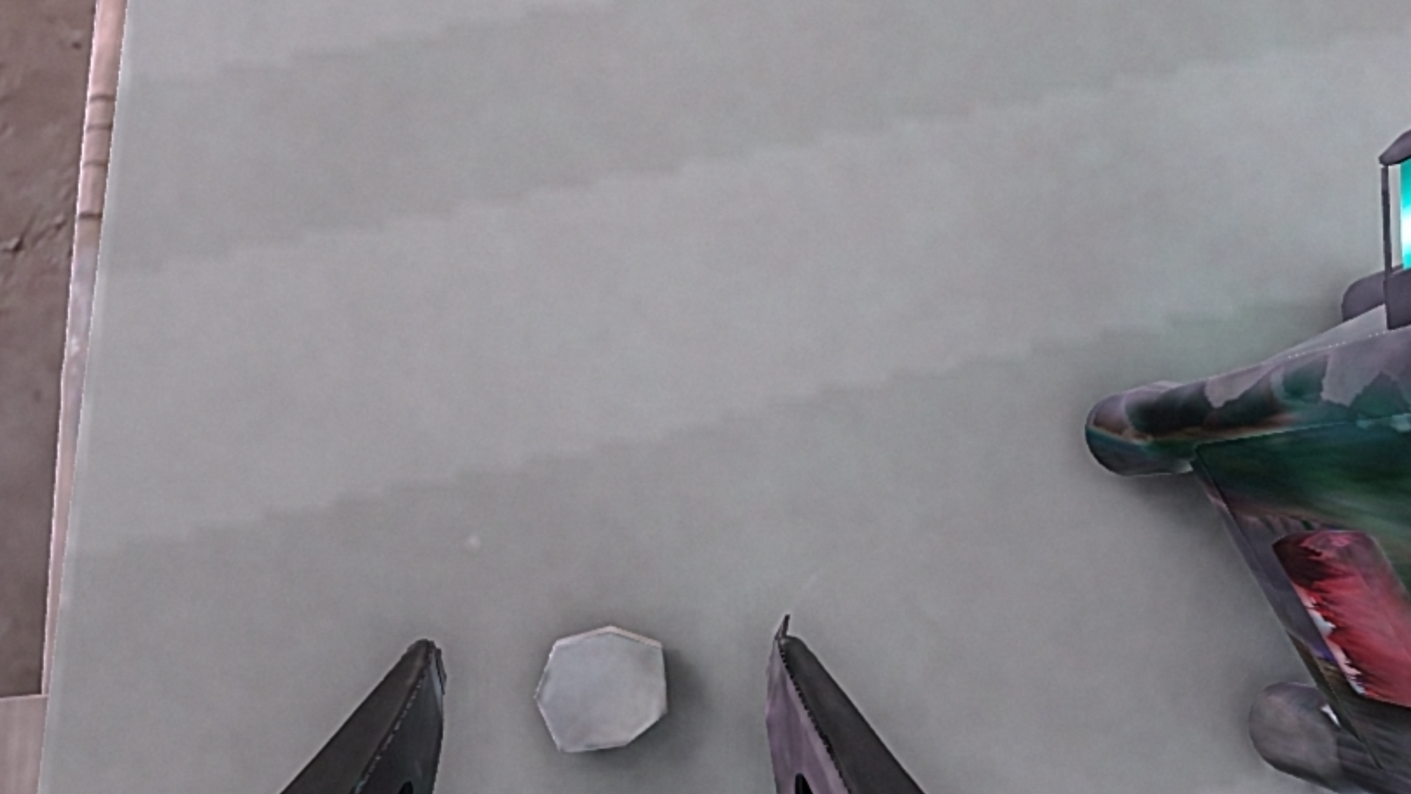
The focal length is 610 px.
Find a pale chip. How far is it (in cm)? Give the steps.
Position in the image: (586, 691)
Opposite edges: (534, 696), (666, 680)
Size in pixels = √((666 - 534)² + (696 - 680)²) = 133 px
Real size ≈ 2.4 cm
Depth = focal length × real size / size in pixels = 610 × 2.4 / 133 = 11.0 cm
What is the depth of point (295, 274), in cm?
12.8
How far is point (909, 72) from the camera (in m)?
0.135
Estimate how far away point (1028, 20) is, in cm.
13.7
